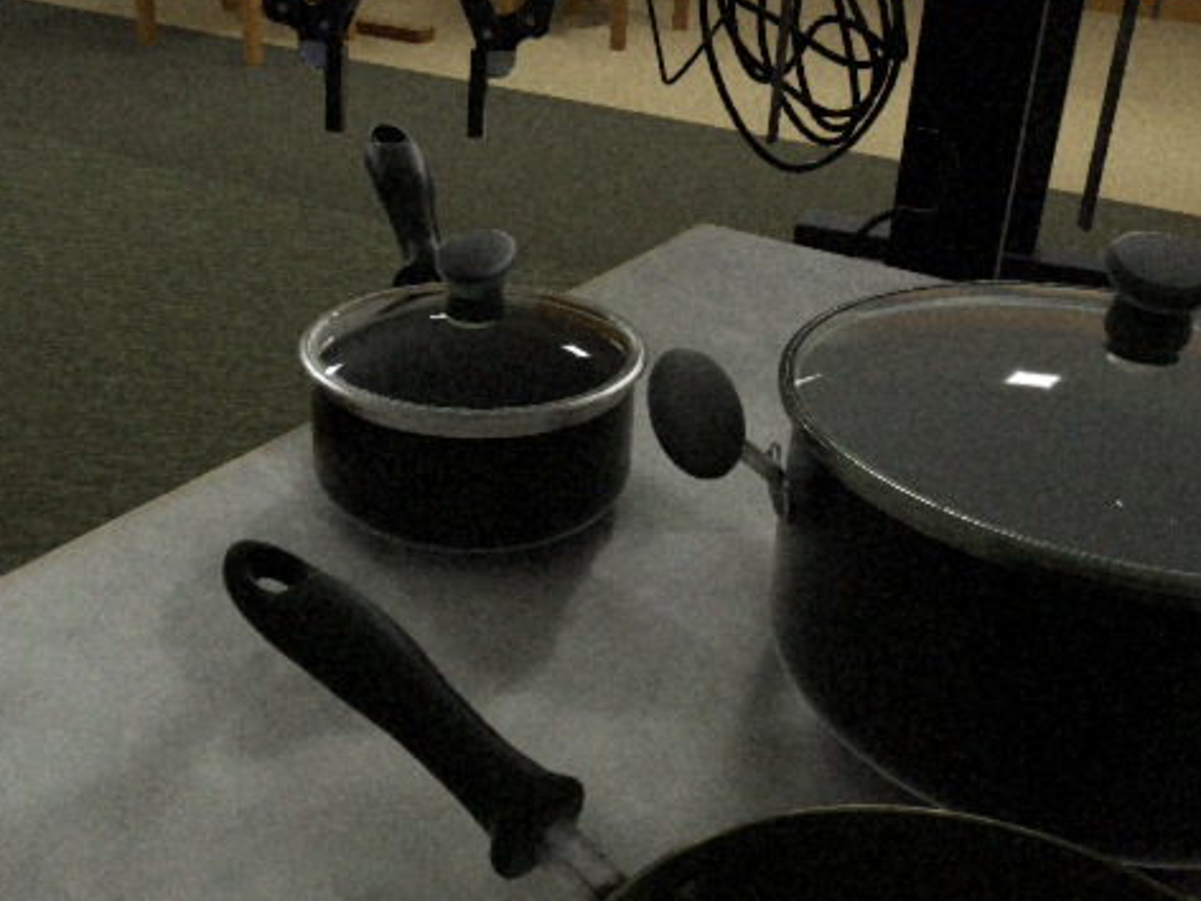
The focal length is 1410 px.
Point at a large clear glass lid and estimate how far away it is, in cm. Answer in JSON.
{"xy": [1021, 428], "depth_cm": 43.4}
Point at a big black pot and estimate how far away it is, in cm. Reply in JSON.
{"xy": [1138, 698], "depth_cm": 40.2}
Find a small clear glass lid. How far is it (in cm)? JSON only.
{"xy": [459, 352], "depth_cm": 57.9}
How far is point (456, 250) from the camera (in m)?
0.595
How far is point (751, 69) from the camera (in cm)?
114.8
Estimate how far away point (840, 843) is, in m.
0.405
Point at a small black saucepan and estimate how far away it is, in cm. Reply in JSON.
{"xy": [456, 512], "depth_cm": 57.5}
